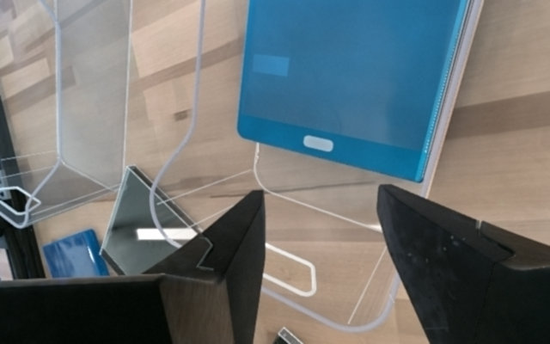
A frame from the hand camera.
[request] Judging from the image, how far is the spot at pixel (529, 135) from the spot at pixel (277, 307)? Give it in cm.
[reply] 23.9 cm
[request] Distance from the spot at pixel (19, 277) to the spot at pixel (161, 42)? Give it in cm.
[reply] 45.1 cm
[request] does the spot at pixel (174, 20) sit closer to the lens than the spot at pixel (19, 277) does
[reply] yes
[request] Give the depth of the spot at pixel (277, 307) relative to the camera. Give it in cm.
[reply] 32.1 cm
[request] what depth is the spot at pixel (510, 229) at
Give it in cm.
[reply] 21.4 cm
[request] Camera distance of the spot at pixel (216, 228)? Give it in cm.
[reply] 7.7 cm
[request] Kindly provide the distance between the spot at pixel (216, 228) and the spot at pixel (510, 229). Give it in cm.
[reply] 21.1 cm
